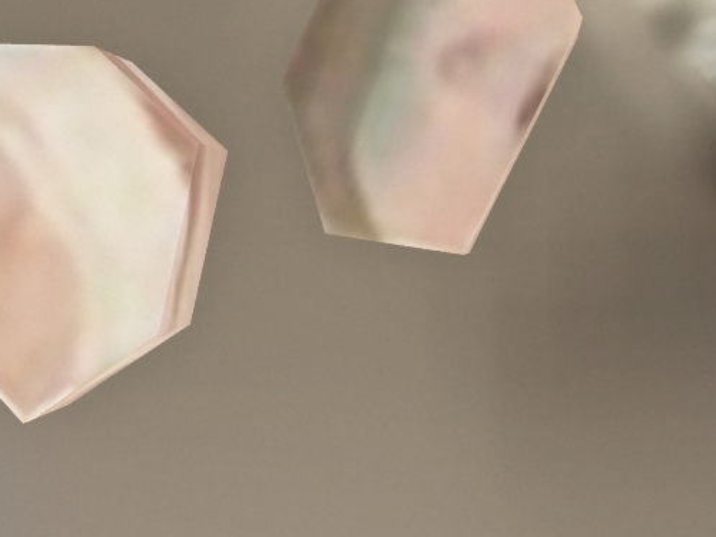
| depth to the point at (373, 26) | 0.14m. |
| Euclidean the point at (85, 151)–the point at (395, 108) | 0.04m. |
| the point at (85, 352) depth (from camera) | 0.15m. |
| distance camera to the point at (395, 108) | 0.14m. |
| depth of the point at (36, 189) | 0.15m. |
| the point at (85, 151) camera depth | 0.15m. |
| distance from camera to the point at (13, 365) | 0.15m. |
